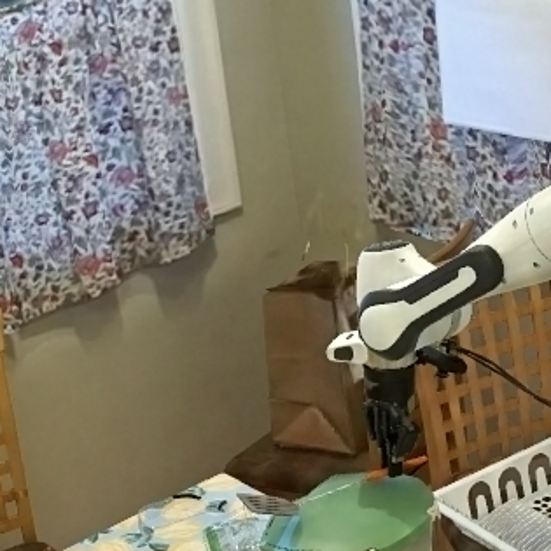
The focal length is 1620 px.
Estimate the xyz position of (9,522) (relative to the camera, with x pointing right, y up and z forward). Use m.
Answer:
(-0.575, -0.533, 3.529)

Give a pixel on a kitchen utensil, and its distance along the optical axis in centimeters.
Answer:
(272, 502), 237.6 centimeters

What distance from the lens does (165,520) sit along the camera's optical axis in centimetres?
294.1

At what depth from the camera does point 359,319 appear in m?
2.229

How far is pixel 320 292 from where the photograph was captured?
3.633 m

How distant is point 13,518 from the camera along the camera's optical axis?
3.529 meters

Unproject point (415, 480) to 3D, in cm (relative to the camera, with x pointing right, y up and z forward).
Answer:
(21.2, -31.0, 245.9)

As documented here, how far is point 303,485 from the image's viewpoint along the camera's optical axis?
3.687 m

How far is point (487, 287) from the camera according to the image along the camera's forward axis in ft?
6.901

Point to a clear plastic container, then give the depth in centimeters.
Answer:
(223, 534), 273.8 centimeters

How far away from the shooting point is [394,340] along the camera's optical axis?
2.198 meters

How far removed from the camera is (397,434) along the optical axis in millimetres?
2403

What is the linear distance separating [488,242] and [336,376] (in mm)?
1579
